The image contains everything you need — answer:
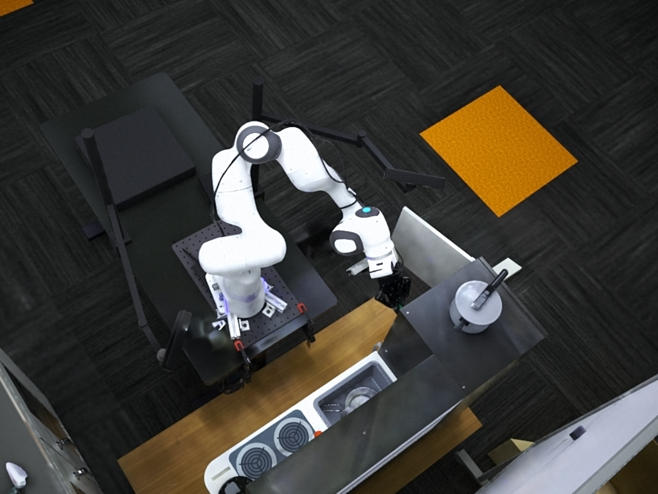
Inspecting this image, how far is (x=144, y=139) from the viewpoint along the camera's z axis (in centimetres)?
256.8

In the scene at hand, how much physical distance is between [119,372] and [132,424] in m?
0.231

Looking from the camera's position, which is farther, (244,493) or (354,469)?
(244,493)

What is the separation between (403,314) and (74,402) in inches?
63.25

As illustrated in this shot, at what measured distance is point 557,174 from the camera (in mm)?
3661

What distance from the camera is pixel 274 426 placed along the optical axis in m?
2.108

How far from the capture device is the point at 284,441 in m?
2.091

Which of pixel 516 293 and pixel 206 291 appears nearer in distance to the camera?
pixel 206 291

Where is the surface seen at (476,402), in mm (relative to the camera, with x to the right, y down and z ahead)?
(641, 678, 3039)

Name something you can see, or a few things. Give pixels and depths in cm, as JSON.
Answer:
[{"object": "tissue", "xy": [18, 478], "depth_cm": 172.8}, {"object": "pressure cooker lid", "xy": [477, 306], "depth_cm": 184.2}]

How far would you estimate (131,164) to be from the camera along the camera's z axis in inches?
98.94

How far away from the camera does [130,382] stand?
2.905m

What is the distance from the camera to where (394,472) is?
8.552 feet

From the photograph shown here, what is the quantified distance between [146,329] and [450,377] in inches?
34.22

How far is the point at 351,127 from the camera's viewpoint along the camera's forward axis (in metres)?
3.645

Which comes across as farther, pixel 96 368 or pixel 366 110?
pixel 366 110

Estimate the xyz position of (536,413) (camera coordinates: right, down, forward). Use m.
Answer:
(0.907, 0.725, 3.049)

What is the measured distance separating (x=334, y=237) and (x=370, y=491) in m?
1.067
